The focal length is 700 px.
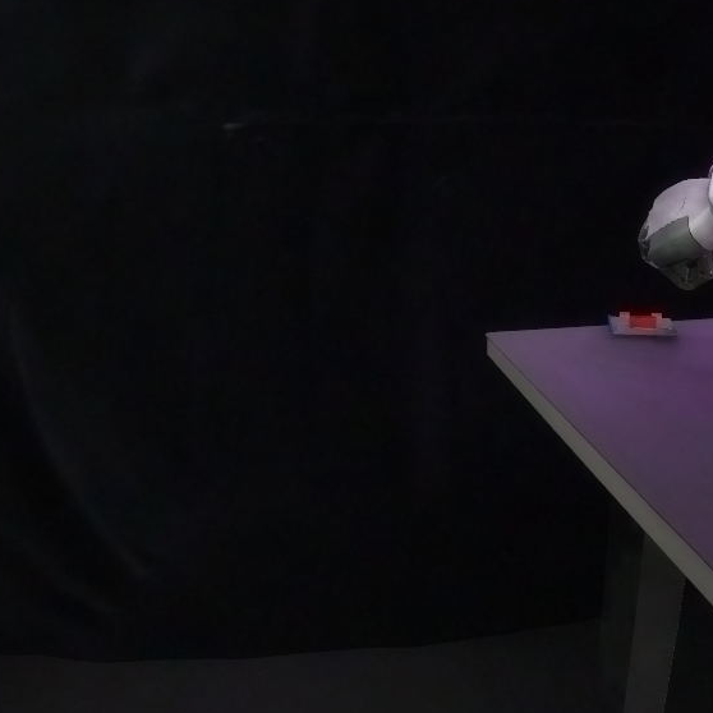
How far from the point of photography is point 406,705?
121.6 centimetres

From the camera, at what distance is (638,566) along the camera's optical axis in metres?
0.588

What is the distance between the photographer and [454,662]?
4.351 feet

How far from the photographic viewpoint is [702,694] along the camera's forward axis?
3.642ft

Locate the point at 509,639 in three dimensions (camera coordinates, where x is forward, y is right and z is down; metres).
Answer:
(1.377, 0.301, 0.605)

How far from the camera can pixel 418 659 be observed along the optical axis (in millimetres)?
1346

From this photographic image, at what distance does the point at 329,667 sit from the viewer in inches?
52.91

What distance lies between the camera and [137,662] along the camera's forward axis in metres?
1.370

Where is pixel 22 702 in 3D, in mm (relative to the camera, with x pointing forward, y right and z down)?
(1228, -722, 699)

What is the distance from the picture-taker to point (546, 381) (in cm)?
66.5

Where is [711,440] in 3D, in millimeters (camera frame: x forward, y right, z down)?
(494, 275, 69)

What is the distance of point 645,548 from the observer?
57.6 cm
